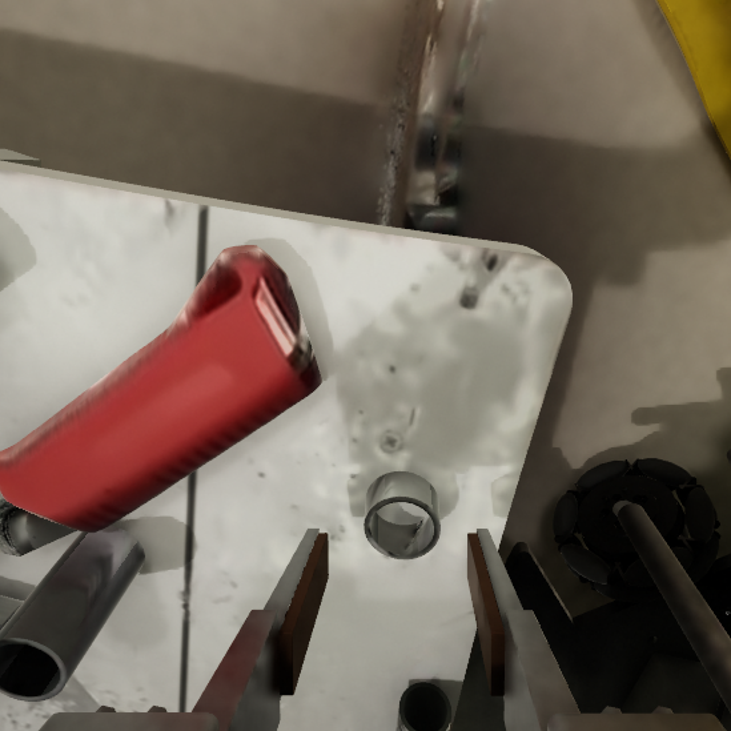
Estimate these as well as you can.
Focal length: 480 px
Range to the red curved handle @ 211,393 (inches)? 5.9 inches
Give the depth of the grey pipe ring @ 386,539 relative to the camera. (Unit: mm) 173 millimeters
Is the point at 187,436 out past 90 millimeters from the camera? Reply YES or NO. YES
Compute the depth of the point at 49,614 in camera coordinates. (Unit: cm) 16.2 centimeters
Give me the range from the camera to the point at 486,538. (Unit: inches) 5.9 inches
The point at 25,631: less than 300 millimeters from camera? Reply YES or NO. YES
